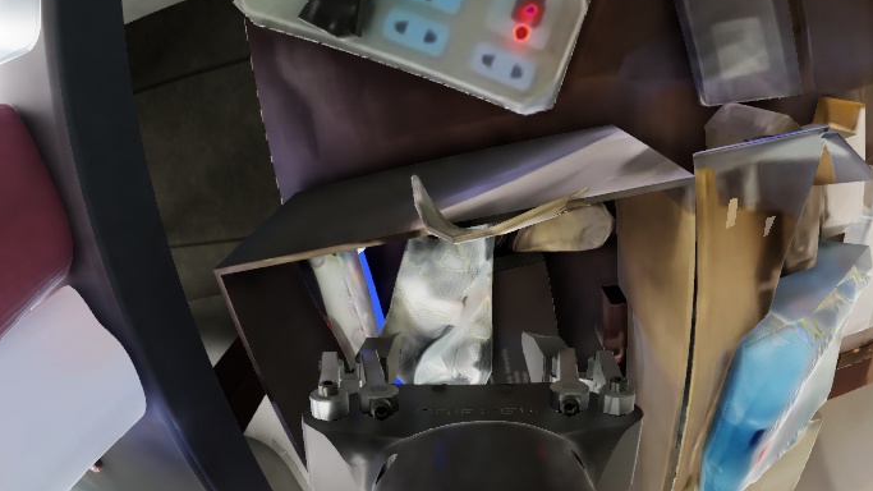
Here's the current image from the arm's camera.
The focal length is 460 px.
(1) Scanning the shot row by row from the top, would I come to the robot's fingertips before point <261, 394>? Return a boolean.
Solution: True.
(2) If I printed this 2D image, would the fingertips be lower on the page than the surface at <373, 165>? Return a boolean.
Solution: True.
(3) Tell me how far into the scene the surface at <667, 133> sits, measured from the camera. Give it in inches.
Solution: 10.6 inches.
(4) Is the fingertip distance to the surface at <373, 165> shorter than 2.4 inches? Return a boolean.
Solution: False
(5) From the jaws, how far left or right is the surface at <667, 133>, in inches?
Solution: Right 5.4 inches.
